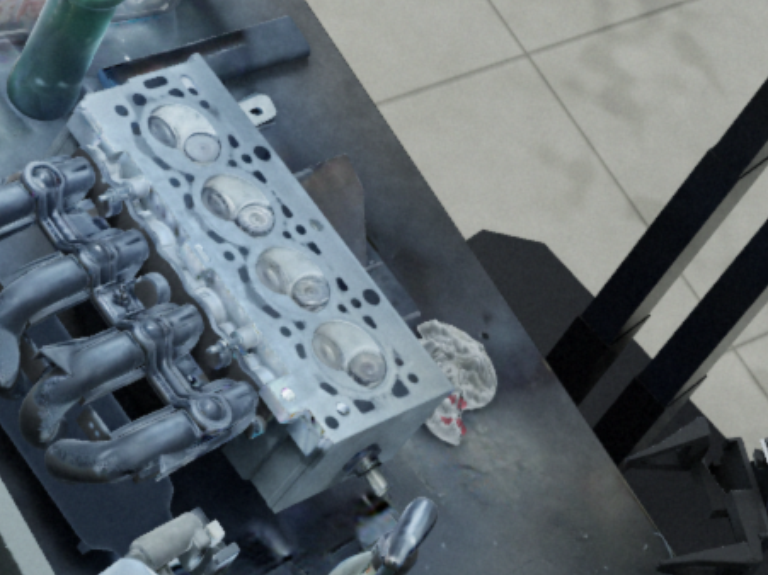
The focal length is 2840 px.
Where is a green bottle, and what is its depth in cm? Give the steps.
Pixel: (85, 14)
Opposite edges: (39, 17), (98, 47)
Apparent span = √((98 − 39)² + (47 − 17)²) = 66 px
Actual span ≈ 6.2 cm
Distance = focal length × actual span / apparent span = 2840 × 6.2 / 66 = 266.8 cm
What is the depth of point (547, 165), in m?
4.138
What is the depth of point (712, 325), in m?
3.069
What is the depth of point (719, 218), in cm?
306.9
